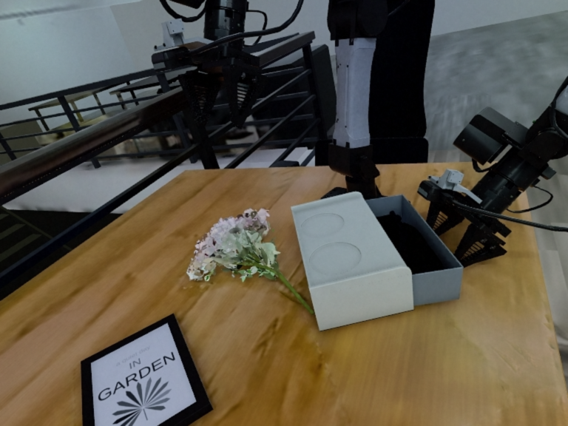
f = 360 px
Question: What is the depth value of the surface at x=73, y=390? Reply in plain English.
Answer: The estimated depth of the surface at x=73, y=390 from the camera is 53.5 centimeters.

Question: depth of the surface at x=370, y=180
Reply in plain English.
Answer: The range from the camera to the surface at x=370, y=180 is 75.6 centimeters.

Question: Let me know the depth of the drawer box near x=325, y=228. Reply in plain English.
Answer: From the look of it, the drawer box near x=325, y=228 is 63.0 centimeters from the camera.

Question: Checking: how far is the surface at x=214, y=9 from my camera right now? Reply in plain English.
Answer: The surface at x=214, y=9 has a depth from the camera of 49.4 centimeters.

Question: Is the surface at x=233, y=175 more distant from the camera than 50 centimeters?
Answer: yes

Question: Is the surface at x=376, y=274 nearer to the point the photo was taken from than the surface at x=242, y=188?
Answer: yes

